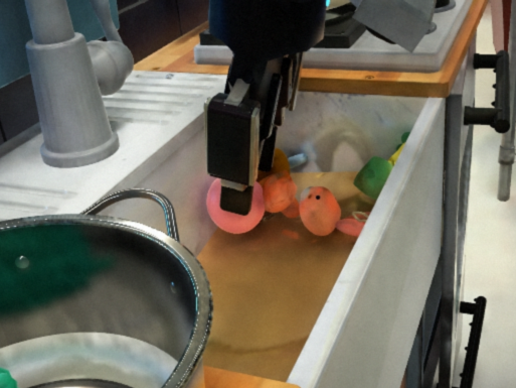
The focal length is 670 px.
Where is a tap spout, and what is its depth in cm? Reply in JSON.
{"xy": [43, 28], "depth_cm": 39.5}
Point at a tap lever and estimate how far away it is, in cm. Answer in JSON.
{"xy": [99, 6], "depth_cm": 44.3}
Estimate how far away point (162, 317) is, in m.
0.23
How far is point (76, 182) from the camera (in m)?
0.40
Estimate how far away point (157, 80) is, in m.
0.56
